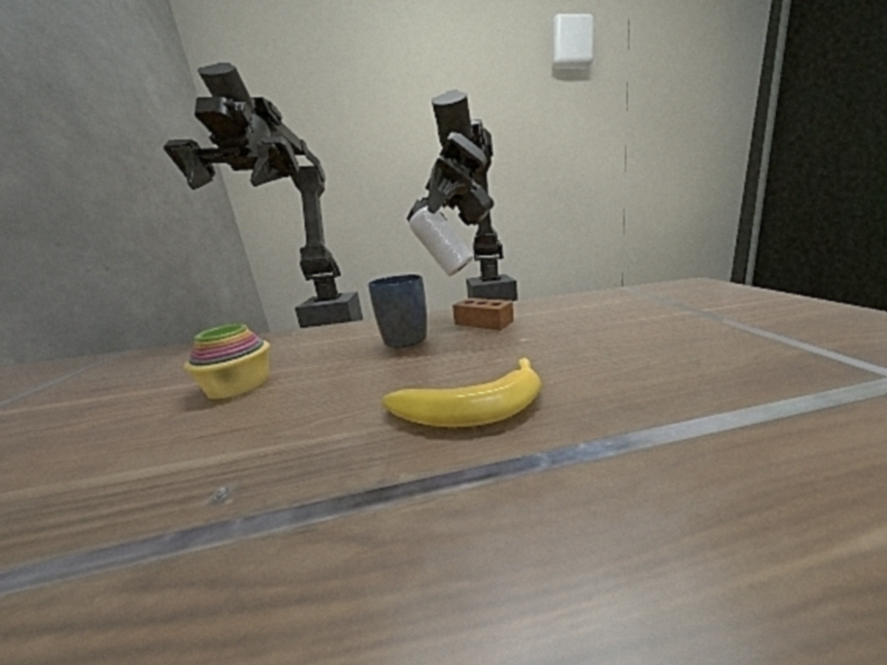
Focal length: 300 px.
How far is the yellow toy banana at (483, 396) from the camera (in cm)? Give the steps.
Real size ≈ 13.7 cm
Edge pixels: (403, 417), (541, 381)
Apparent size = √((541 - 403)² + (417 - 381)²) = 143 px
Depth = focal length · real size / apparent size = 300 · 13.7 / 143 = 28.7 cm
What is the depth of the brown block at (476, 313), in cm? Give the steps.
Real size ≈ 10.8 cm
Edge pixels: (454, 312), (513, 316)
Apparent size = √((513 - 454)² + (316 - 312)²) = 59 px
Depth = focal length · real size / apparent size = 300 · 10.8 / 59 = 54.9 cm
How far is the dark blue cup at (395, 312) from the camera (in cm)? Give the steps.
Real size ≈ 7.7 cm
Edge pixels: (375, 316), (426, 307)
Apparent size = √((426 - 375)² + (316 - 307)²) = 52 px
Depth = focal length · real size / apparent size = 300 · 7.7 / 52 = 44.4 cm
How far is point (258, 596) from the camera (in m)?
0.159
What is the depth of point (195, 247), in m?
1.076
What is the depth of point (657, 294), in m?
0.640
